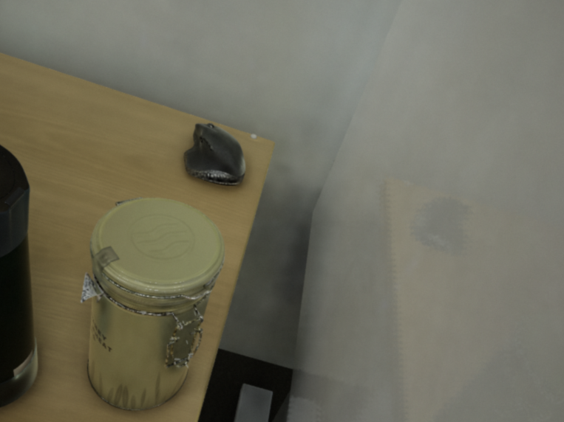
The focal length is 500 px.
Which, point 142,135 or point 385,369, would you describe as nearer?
point 385,369

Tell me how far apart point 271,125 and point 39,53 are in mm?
431

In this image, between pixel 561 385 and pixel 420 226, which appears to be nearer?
pixel 561 385

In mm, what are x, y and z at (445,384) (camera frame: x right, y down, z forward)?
(77, 82, 234)

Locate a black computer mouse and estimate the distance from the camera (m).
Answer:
[215,162], 0.681 m

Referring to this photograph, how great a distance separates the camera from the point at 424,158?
358 millimetres

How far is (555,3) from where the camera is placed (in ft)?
0.778

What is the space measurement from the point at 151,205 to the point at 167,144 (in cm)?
36.5

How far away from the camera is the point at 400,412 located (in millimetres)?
273

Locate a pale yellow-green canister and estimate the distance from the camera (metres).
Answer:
(150,243), 0.346 metres

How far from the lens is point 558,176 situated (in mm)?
195

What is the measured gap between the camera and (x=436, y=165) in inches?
13.01

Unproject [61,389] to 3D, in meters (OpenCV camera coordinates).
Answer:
(-0.188, 0.152, 0.424)

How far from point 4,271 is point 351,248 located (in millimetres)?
308

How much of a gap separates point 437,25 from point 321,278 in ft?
1.017

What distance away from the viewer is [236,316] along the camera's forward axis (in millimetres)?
1273

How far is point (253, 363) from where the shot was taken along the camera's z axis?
4.476 feet

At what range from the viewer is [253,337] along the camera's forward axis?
1.318 metres

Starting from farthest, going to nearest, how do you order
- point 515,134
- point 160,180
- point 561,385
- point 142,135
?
point 142,135 → point 160,180 → point 515,134 → point 561,385
